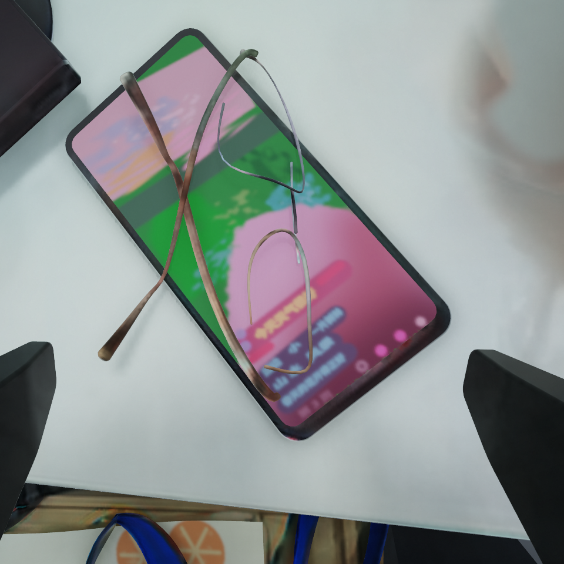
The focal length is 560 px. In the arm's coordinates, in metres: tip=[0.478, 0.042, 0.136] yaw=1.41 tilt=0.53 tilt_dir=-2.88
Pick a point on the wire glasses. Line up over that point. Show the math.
Wire glasses: at (111, 343)
Spot straight below the gripper: (304, 355)
Offset right in the image ≈ -0.067 m
Offset up in the image ≈ 0.003 m
Image right, in the arm's axes = (cos(yaw), sin(yaw)) = (cos(1.41), sin(1.41)) = (0.160, 0.987)
Image up, in the arm's axes = (-sin(yaw), cos(yaw)) = (-0.987, 0.160)
Move = offset right × image right + offset up × image up = -0.067 × (0.160, 0.987) + 0.003 × (-0.987, 0.160) = (-0.014, -0.066) m
Goal = tip + move = (0.478, 0.042) + (-0.014, -0.066) = (0.464, -0.024) m
Distance to move = √((-0.014)² + (-0.066)²) = 0.067 m
Lined up already (within 0.02 m)? 0.067 ≥ 0.02, so no
